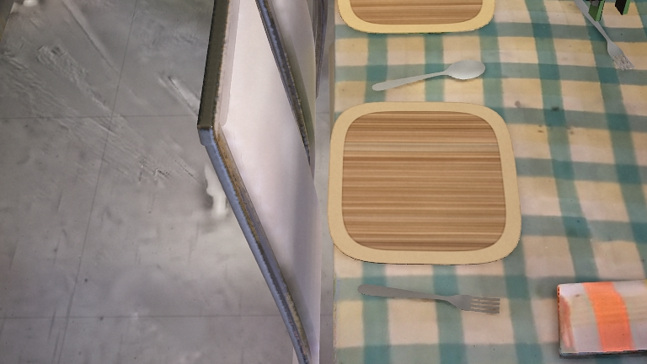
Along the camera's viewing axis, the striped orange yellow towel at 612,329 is 3.4 feet out.
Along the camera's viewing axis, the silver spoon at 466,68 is 4.3 feet out.
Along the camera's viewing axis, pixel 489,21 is 4.5 feet out.
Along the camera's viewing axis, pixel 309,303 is 4.1 feet out.
